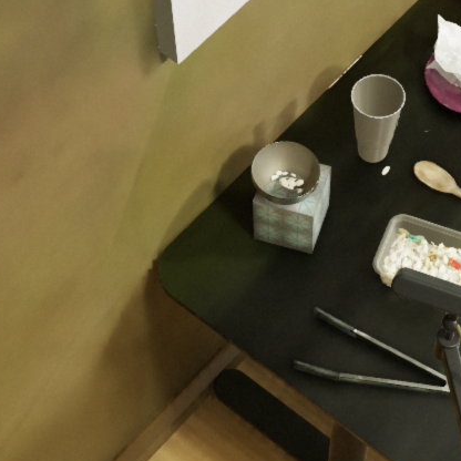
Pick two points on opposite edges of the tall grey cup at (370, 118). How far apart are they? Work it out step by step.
Real size: about 8.0 cm
Opposite edges: (354, 118), (398, 118)
Size in pixels = 398 - 354 = 44 px
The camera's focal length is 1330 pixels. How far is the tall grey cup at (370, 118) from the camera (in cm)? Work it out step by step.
Distance from the camera = focal length * real size / size in pixels = 1330 * 8.0 / 44 = 241.8 cm
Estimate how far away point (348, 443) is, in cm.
268.4
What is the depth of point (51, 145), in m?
1.947
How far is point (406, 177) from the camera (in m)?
2.545
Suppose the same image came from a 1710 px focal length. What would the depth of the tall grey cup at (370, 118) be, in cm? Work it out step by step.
Distance from the camera = focal length * real size / size in pixels = 1710 * 8.0 / 44 = 310.9 cm
